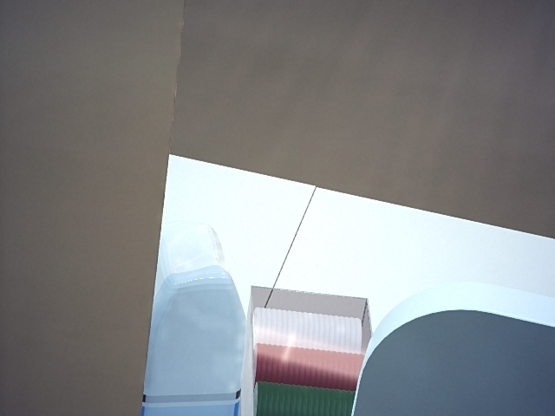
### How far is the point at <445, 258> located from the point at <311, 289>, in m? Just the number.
0.119

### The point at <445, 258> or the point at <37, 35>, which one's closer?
point at <37, 35>

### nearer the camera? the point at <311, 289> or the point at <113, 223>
point at <113, 223>

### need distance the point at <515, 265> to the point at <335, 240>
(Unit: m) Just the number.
0.134

